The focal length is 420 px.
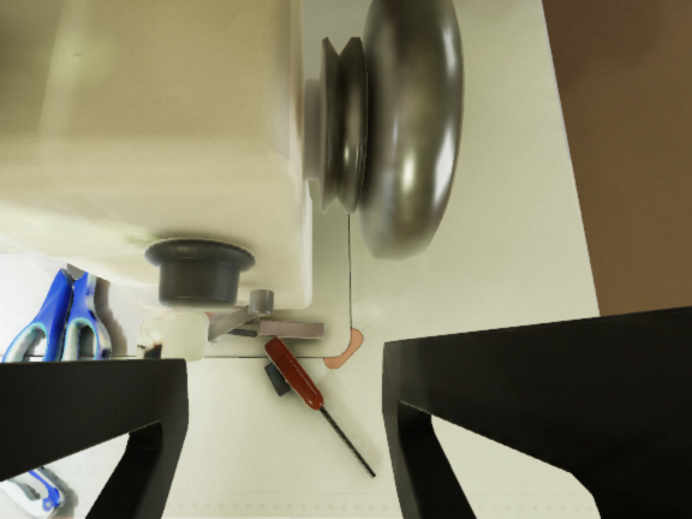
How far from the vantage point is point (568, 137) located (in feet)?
4.398

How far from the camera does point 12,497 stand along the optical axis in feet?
0.926

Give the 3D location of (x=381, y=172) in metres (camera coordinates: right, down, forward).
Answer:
(0.011, -0.030, 0.149)

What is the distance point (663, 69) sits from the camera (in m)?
1.438

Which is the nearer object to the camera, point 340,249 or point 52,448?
point 52,448

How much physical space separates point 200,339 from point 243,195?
147 mm

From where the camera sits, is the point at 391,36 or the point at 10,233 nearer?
the point at 391,36

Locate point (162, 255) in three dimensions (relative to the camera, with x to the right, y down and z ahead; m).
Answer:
(-0.084, -0.002, 0.186)

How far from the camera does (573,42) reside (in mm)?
1443

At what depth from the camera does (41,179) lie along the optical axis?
133 mm

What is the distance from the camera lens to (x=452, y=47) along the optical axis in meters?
0.136

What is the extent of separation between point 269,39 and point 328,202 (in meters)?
0.065

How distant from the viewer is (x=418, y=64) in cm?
13.4

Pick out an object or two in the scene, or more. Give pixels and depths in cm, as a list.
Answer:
- blue handled scissors (54,327): 31.1 cm
- sewing machine dial (194,274): 18.5 cm
- red screwdriver (279,356): 31.8 cm
- sewing machine handwheel (391,165): 14.3 cm
- off-white block (153,340): 25.8 cm

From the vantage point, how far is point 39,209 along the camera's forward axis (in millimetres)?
146

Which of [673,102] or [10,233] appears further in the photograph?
[673,102]

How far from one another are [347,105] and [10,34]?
121 mm

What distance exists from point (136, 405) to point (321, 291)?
29.4 cm
